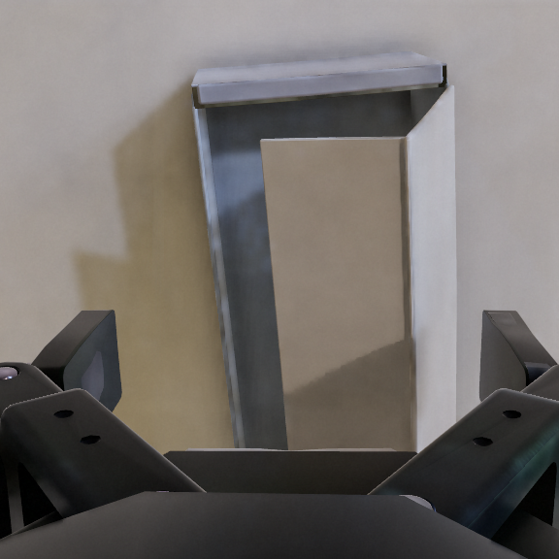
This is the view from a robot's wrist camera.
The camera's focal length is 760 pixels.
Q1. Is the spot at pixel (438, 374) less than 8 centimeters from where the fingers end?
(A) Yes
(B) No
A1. (A) Yes

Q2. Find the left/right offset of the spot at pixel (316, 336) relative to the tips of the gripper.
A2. 0.4 centimeters to the right

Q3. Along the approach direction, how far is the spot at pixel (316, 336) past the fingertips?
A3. 0.5 centimeters

